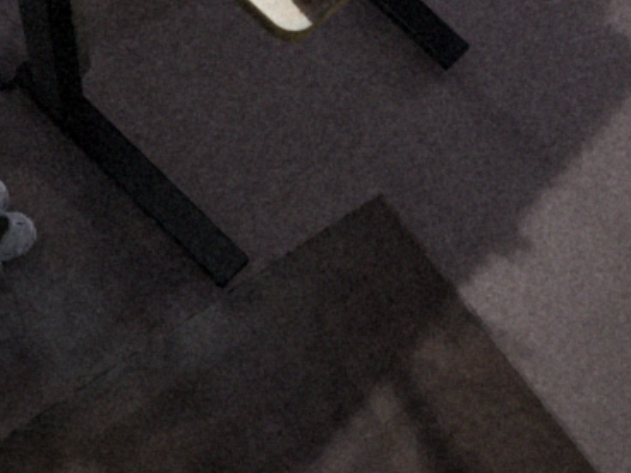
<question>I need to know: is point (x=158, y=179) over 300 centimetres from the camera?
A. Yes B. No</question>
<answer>B</answer>
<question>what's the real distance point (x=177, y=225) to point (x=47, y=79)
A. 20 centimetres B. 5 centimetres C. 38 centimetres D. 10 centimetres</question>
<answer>C</answer>
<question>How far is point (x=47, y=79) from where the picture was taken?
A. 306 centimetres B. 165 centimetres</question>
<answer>B</answer>
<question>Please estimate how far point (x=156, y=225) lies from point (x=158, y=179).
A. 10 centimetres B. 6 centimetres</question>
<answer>A</answer>
